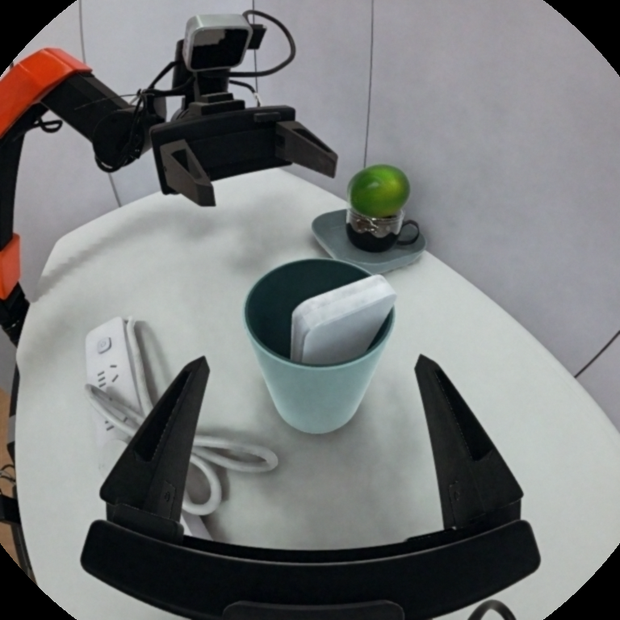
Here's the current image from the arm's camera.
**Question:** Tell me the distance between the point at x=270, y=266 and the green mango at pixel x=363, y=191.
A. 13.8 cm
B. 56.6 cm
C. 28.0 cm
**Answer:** A

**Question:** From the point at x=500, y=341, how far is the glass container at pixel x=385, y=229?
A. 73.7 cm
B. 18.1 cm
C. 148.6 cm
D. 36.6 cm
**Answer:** B

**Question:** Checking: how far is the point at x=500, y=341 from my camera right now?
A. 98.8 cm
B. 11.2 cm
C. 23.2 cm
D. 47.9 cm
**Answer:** C

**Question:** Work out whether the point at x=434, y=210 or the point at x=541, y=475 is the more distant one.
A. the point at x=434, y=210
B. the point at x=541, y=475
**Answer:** A

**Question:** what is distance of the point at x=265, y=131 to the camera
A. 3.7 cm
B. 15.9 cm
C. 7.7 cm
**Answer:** B

